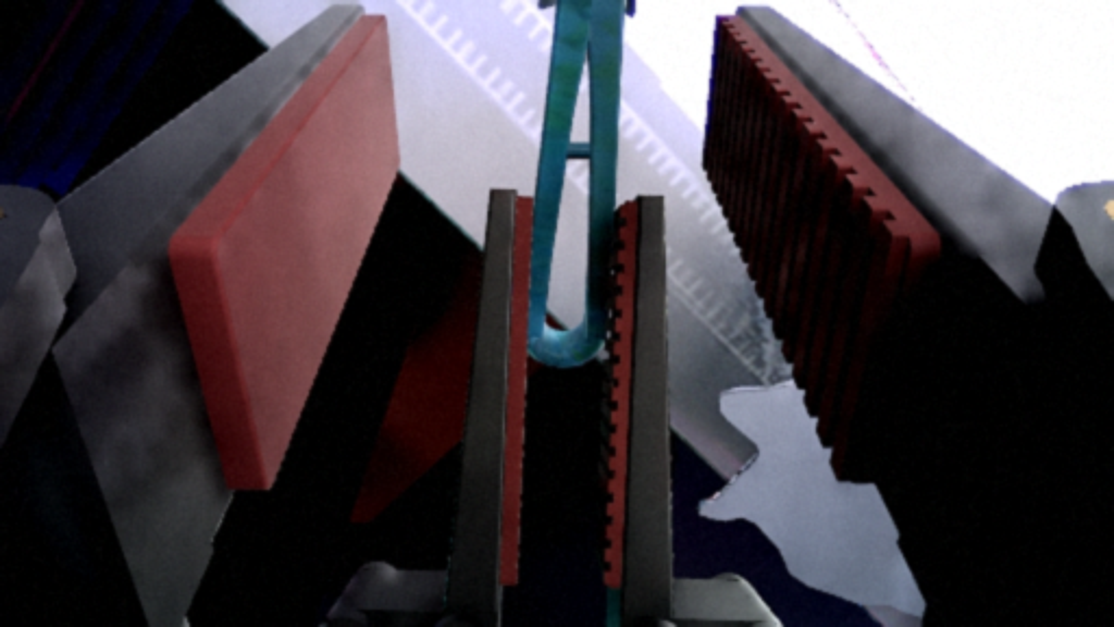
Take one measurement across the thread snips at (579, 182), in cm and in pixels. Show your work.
True size ≈ 1.5 cm
Opposite edges: (535, 181), (615, 184)
Size in pixels = √((615 - 535)² + (184 - 181)²) = 80 px
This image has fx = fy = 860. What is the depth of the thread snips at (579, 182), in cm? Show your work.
Distance from the camera = focal length · true size / size in pixels = 860 · 1.5 / 80 = 16.1 cm
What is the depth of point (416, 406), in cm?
109.9
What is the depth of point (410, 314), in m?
0.984
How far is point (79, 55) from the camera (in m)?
0.779
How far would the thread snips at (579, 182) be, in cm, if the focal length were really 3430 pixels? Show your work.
Distance from the camera = focal length · true size / size in pixels = 3430 · 1.5 / 80 = 64.3 cm
